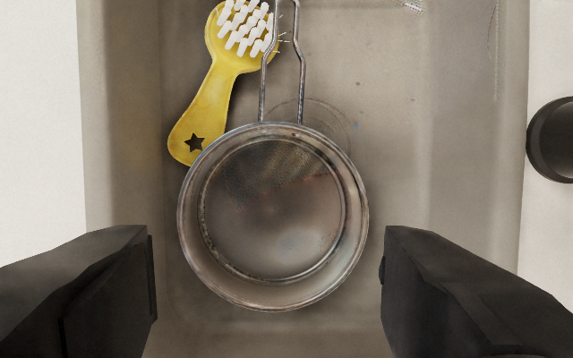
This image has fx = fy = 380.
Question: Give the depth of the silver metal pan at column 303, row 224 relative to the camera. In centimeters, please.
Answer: It's about 22.5 cm away.

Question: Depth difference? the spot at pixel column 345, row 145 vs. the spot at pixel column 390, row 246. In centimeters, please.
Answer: About 14.2 cm.

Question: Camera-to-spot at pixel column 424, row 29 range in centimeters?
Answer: That's 22.1 cm.

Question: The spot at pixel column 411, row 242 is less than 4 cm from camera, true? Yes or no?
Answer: no

